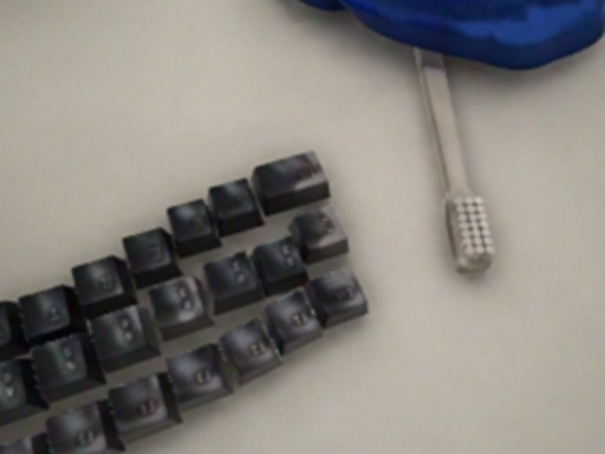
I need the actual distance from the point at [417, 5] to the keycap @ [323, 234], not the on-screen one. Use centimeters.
My estimate is 10.5 centimetres.

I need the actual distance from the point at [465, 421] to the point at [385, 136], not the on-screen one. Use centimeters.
My estimate is 12.3 centimetres.

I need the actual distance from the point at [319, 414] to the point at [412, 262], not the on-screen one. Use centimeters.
My estimate is 6.9 centimetres.

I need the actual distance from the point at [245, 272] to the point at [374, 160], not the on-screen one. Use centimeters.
My estimate is 7.8 centimetres.

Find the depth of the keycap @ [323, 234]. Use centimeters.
I'd say 18.6 centimetres.

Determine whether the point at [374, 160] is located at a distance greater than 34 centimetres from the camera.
no

